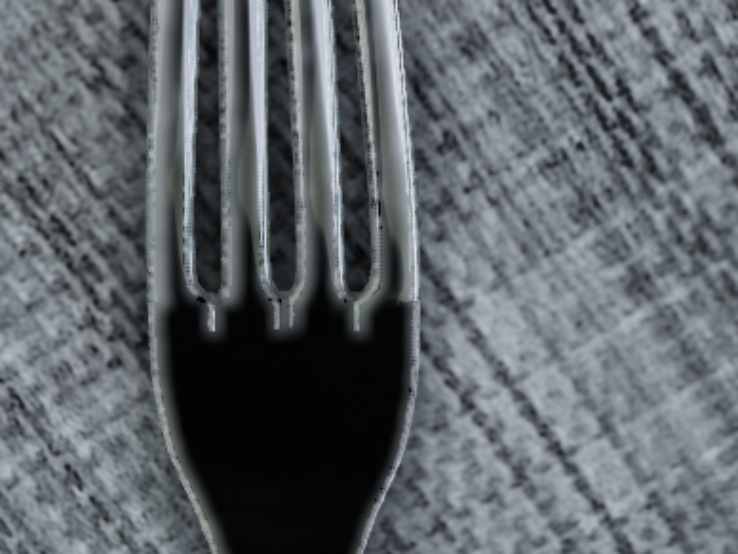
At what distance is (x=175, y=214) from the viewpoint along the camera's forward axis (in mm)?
116

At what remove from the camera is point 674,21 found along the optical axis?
12.0 cm

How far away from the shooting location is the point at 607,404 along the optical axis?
0.13 m

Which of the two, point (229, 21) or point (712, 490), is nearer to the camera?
point (229, 21)

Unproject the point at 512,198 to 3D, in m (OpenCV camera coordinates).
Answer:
(0.012, -0.007, 0.123)

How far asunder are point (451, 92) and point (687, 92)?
0.79 inches

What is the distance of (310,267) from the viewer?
120 millimetres

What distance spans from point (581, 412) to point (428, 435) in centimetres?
1.4

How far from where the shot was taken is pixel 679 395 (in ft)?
0.42

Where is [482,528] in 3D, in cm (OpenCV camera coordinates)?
(1.1, 2.3, 13.1)

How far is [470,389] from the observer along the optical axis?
0.419 ft

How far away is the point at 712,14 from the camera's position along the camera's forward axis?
0.12 m

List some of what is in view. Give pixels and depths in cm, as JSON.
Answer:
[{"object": "silver fork", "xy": [324, 417], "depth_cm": 12.5}]

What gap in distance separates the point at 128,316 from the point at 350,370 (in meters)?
0.02

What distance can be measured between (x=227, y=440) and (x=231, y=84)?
1.30 inches

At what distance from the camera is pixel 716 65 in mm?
121
